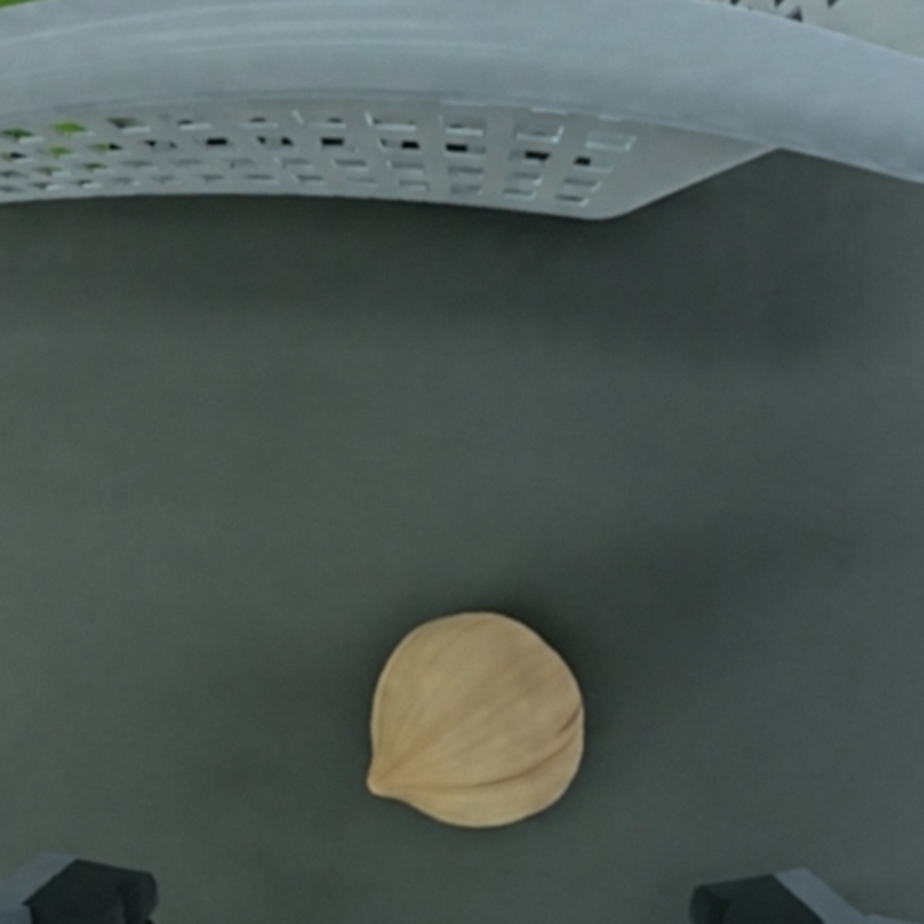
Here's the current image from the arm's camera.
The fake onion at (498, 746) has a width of 1.5 inches.
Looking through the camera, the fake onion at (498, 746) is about 4.5 inches away.
